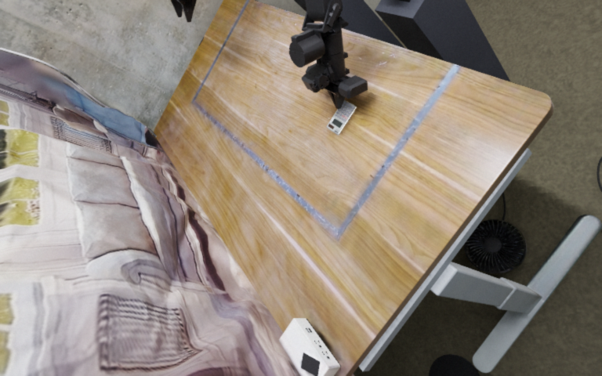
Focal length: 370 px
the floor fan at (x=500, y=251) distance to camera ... 135.1 centimetres
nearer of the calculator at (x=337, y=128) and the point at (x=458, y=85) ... the point at (x=458, y=85)
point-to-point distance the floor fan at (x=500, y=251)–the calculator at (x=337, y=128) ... 83.2 centimetres
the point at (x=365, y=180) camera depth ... 87.6 centimetres
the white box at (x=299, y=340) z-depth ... 81.7 centimetres
